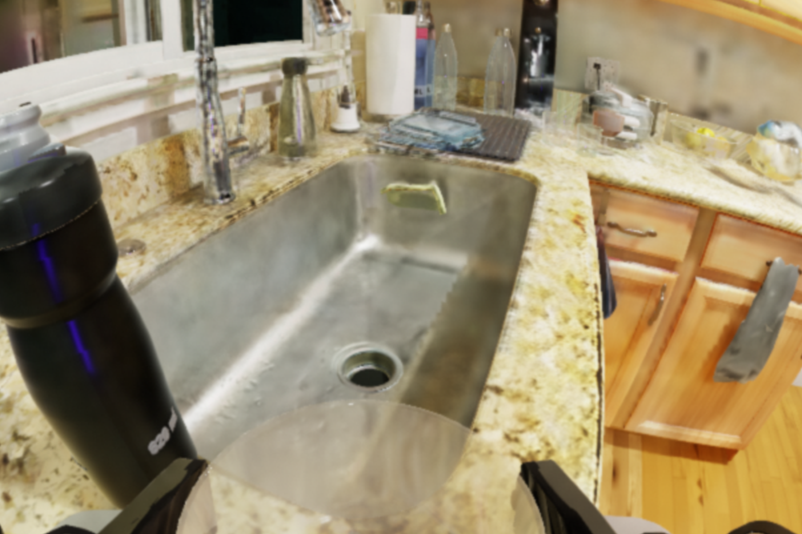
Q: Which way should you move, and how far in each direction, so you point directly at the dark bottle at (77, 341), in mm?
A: 116 mm to the left / 24 mm up
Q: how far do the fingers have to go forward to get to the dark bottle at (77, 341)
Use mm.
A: 45 mm
